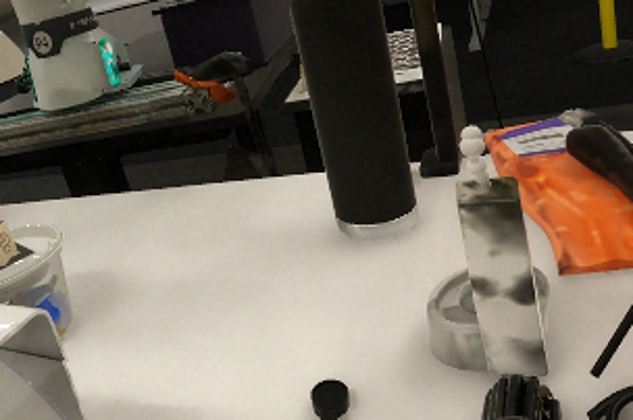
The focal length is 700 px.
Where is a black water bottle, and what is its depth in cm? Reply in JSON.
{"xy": [380, 198], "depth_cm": 59.2}
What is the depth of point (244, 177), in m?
1.10
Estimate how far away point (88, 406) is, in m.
0.49
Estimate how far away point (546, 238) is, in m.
0.54
